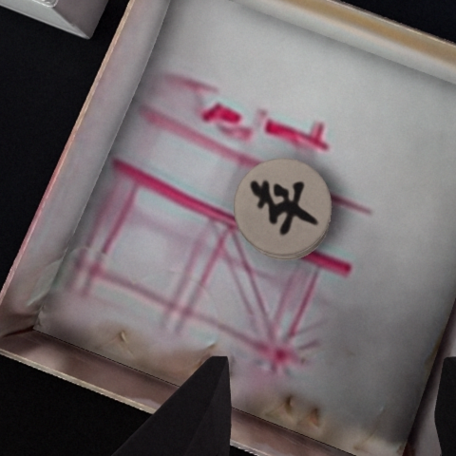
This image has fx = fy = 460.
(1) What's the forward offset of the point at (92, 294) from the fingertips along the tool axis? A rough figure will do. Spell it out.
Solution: six centimetres
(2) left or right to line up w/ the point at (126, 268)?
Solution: left
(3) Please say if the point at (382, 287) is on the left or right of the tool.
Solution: right
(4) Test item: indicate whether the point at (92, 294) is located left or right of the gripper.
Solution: left
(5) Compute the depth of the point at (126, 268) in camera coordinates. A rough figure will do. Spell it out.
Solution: fourteen centimetres
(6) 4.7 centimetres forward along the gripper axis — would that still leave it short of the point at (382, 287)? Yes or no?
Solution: yes
